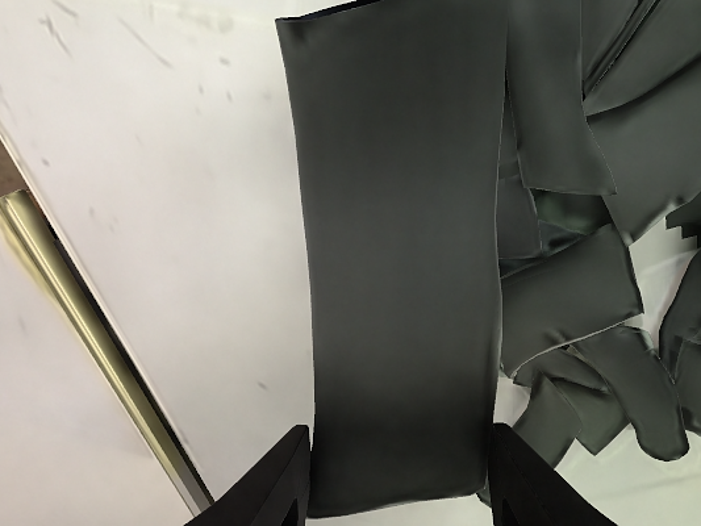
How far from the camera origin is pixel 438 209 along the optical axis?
7.2 cm

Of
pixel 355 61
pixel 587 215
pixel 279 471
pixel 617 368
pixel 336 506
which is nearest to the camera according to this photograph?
pixel 355 61

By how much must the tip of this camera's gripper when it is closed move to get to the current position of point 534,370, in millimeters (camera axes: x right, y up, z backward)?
(90, -17, -153)

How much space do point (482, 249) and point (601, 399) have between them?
0.753 ft

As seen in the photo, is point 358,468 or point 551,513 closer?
point 551,513

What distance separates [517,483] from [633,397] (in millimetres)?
223

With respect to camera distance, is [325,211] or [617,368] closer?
[325,211]

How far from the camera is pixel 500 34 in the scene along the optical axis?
61 mm

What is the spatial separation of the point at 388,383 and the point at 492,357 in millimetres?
22

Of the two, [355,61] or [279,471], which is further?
[279,471]

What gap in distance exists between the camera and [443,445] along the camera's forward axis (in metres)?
0.10

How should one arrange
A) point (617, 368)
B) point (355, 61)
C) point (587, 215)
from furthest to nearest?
point (617, 368) > point (587, 215) > point (355, 61)

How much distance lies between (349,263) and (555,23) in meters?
0.16

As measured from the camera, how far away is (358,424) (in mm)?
100

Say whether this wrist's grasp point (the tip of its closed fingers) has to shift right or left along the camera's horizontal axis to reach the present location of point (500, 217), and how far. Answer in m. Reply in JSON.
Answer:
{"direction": "right", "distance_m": 0.060}

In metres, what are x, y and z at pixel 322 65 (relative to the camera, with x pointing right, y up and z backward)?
(-0.003, 0.025, -0.063)

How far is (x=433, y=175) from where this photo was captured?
68 mm

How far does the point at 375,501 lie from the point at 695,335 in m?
0.23

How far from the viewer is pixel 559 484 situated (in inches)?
2.93

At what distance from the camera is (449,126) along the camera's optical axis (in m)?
0.06

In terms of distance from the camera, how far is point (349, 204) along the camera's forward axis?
7.5 centimetres

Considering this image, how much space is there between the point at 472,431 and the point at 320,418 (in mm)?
33

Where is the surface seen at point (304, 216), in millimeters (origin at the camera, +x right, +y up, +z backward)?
(-8, 8, -86)

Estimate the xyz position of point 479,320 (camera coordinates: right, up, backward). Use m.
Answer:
(0.024, -0.011, -0.090)

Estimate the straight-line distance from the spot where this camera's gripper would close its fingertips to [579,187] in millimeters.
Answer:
122

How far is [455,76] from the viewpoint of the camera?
0.199ft

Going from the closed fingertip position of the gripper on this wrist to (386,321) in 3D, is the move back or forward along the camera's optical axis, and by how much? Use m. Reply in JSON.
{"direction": "back", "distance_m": 0.021}
